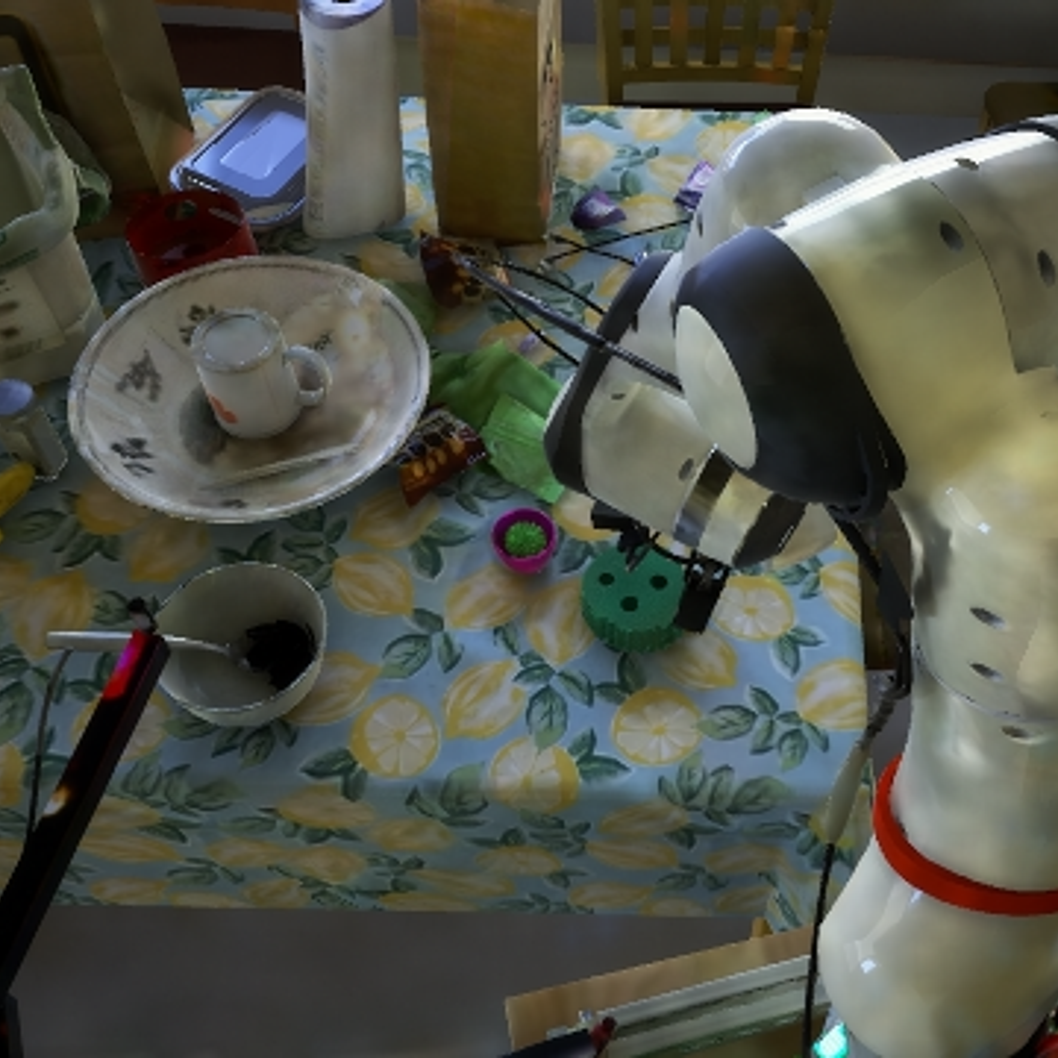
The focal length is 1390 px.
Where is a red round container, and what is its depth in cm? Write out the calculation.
Location: (151, 245)
Edges: (129, 249), (243, 214)
Size in pixels = sqrt((243 - 129)**2 + (249 - 214)**2) = 119 px
True size ~ 12.0 cm
Depth = focal length * true size / size in pixels = 1390 * 12.0 / 119 = 140.2 cm
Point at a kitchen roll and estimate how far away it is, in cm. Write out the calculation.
Location: (339, 107)
Edges: (305, 119), (399, 117)
Size in pixels = sqrt((399 - 305)**2 + (119 - 117)**2) = 94 px
True size ~ 9.4 cm
Depth = focal length * true size / size in pixels = 1390 * 9.4 / 94 = 139.0 cm
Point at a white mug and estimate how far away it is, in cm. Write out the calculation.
Location: (248, 407)
Edges: (230, 309), (288, 425)
Size in pixels = sqrt((288 - 230)**2 + (425 - 309)**2) = 130 px
True size ~ 12.2 cm
Depth = focal length * true size / size in pixels = 1390 * 12.2 / 130 = 130.4 cm
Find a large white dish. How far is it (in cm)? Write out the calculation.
Location: (154, 439)
Edges: (68, 389), (428, 389)
Size in pixels = 428 - 68 = 360 px
True size ~ 33.2 cm
Depth = focal length * true size / size in pixels = 1390 * 33.2 / 360 = 128.2 cm
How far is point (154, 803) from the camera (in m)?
1.172
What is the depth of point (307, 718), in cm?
119.3
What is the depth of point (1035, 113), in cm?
215.0
